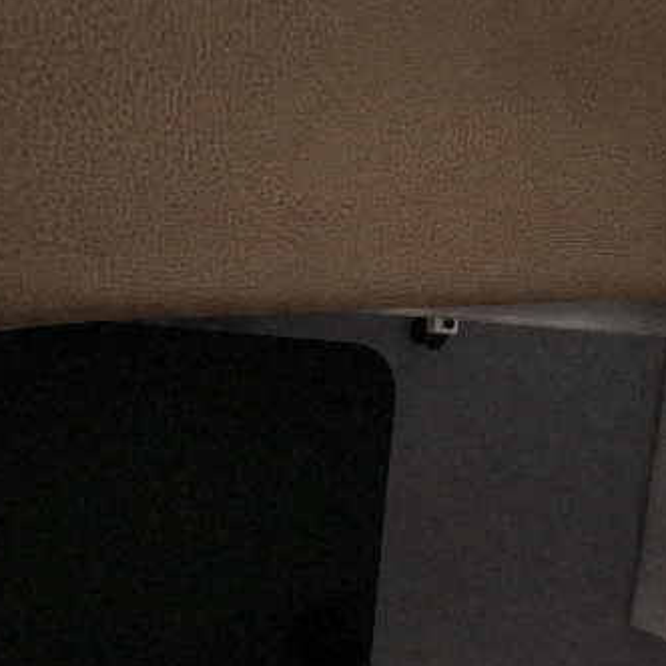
depth gap point column 500, row 348 vs point column 31, row 73 - 1110 millimeters
point column 426, row 402 vs point column 99, row 554 closest - Point column 99, row 554
point column 181, row 165/point column 560, row 518 farther from lens - Point column 560, row 518
range to point column 293, row 283 - 245 millimeters
point column 500, row 348–point column 181, row 165 distance - 1137 millimeters
